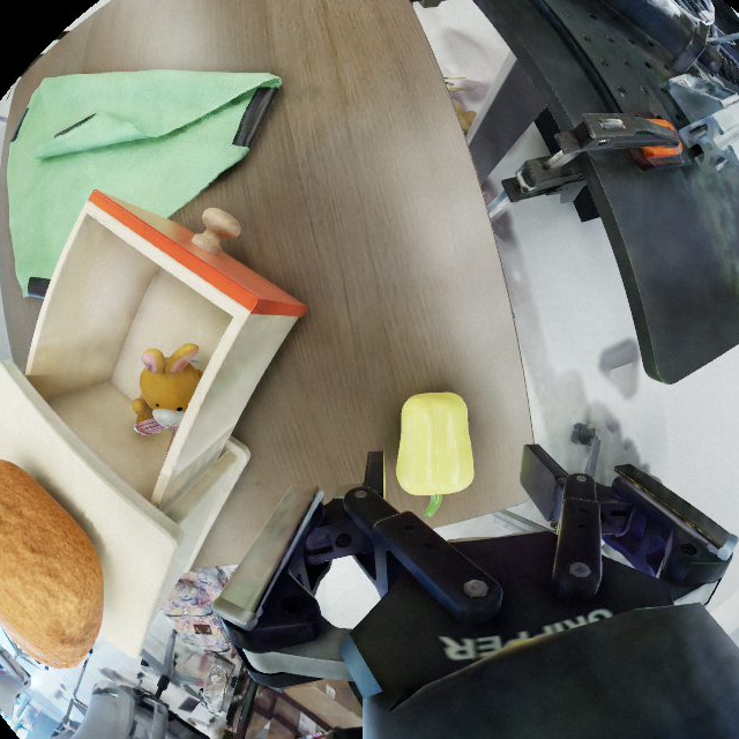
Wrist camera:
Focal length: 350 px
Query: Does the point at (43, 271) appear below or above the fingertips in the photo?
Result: above
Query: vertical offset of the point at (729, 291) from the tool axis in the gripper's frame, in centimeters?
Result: 11 up
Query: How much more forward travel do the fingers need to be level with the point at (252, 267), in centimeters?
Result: 6
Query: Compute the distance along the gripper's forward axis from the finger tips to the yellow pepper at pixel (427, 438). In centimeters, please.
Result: 2
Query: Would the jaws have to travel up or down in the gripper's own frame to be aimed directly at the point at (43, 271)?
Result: up
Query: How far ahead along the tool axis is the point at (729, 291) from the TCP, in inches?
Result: 2
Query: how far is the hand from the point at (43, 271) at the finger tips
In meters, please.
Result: 0.36
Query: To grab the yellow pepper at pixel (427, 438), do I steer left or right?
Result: left
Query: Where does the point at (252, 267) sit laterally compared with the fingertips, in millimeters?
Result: 116 to the left
